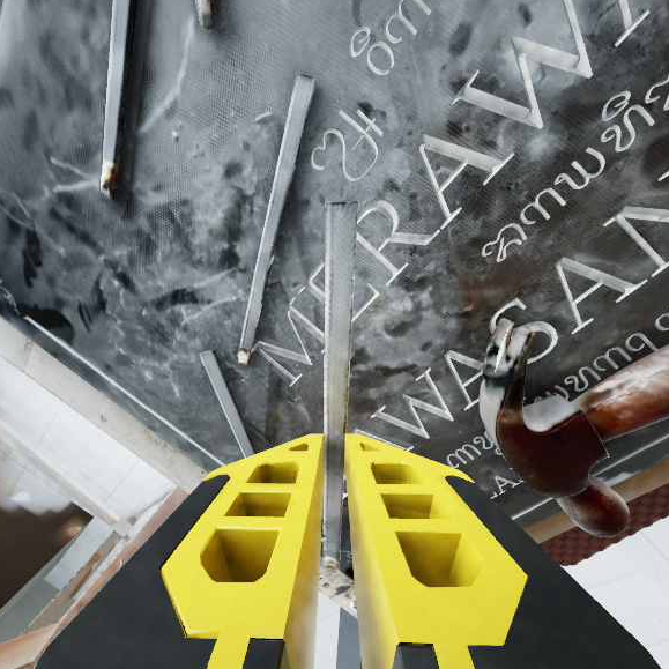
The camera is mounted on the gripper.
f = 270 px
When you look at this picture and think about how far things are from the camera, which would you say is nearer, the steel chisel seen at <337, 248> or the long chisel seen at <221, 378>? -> steel chisel
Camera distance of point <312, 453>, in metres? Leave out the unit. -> 0.072
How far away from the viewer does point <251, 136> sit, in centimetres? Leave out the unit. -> 12.6
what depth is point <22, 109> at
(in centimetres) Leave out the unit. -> 13.1
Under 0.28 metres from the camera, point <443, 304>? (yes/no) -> Yes
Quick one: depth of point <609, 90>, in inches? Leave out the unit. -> 4.4
